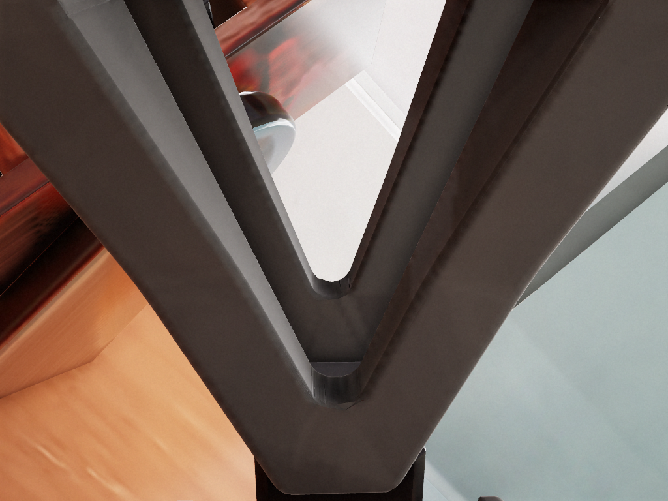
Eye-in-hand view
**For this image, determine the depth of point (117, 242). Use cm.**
6.2 cm.

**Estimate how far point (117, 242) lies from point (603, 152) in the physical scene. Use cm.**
4.1 cm.

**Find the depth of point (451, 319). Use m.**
0.069 m.

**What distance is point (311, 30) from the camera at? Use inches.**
8.2 in.

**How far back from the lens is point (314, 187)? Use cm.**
42.3 cm.

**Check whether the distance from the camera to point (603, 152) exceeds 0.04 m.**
Yes.

